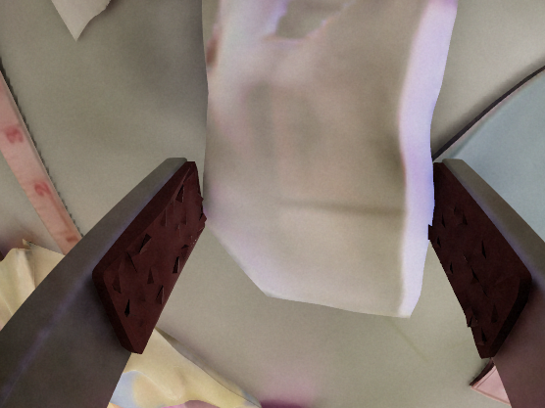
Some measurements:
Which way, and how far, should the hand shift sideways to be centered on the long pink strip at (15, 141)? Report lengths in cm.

12.0 centimeters left

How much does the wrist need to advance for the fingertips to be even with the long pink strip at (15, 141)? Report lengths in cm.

2.8 centimeters

